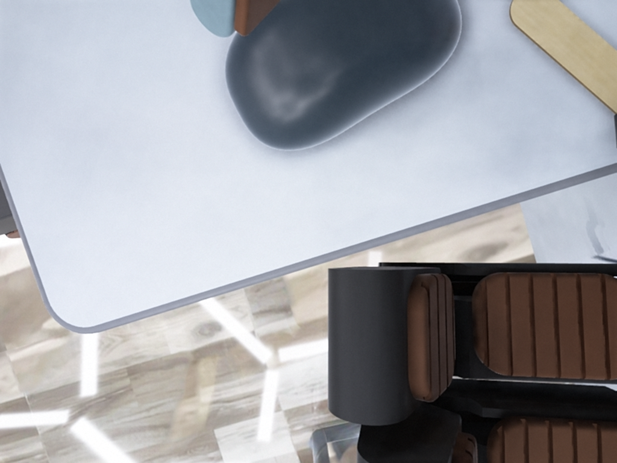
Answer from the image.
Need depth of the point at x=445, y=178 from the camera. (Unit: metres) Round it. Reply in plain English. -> The camera is 0.16 m from the point at x=445, y=178.
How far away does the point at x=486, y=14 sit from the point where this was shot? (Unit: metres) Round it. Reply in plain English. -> It's about 0.16 m away.
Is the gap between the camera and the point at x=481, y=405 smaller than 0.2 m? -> yep
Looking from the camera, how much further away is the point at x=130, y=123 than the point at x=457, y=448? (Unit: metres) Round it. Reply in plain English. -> 0.13 m more distance.
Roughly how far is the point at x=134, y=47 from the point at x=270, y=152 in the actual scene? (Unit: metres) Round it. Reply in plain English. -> Just about 0.08 m.
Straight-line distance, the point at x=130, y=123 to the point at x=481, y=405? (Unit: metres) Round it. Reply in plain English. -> They're about 0.18 m apart.
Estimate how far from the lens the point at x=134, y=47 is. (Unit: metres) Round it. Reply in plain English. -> Roughly 0.17 m.
